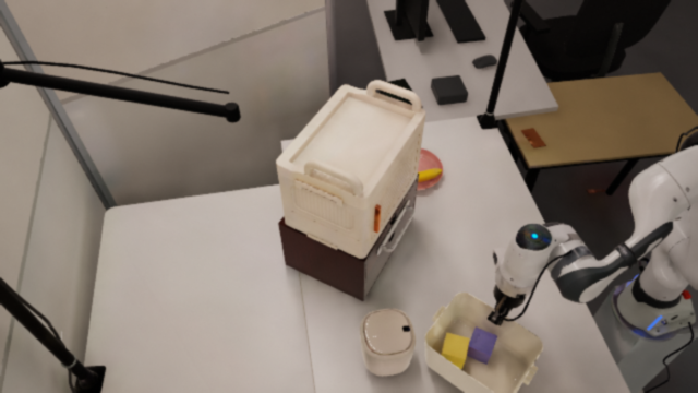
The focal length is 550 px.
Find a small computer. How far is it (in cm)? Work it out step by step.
Location: (443, 96)
Edges: (433, 92), (465, 88)
Span in the image = √((465 - 433)² + (92 - 88)²) = 32 px
Physical span ≈ 12.8 cm
Depth = focal length × physical span / span in the image = 550 × 12.8 / 32 = 220.0 cm
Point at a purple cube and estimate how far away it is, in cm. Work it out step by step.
Location: (479, 336)
Edges: (475, 360), (486, 332)
Span in the image = √((486 - 475)² + (360 - 332)²) = 30 px
Physical span ≈ 8.2 cm
Depth = focal length × physical span / span in the image = 550 × 8.2 / 30 = 150.3 cm
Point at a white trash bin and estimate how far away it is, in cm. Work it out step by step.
Location: (389, 325)
Edges: (387, 309), (387, 375)
Span in the image = 375 - 309 = 66 px
Physical span ≈ 17.0 cm
Depth = focal length × physical span / span in the image = 550 × 17.0 / 66 = 141.7 cm
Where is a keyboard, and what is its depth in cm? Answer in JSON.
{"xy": [454, 18], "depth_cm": 255.3}
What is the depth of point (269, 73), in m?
2.09
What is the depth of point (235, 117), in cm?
79.2
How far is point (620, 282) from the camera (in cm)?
249.9
